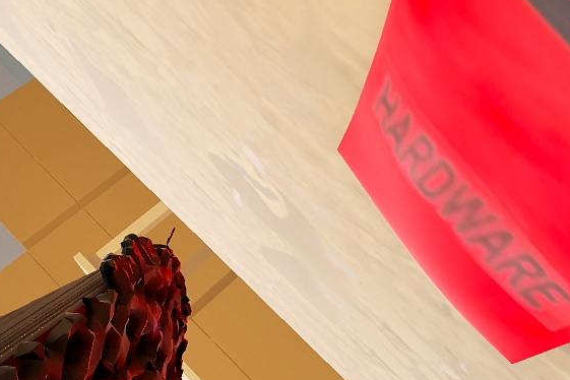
[request] How far in the gripper's pointing direction does the surface at [483, 279] lie beyond the fingertips?
[reply] roughly 12.7 cm
[request] How far to the side of the end effector does the surface at [483, 279] lie?
[reply] 3.6 cm to the right
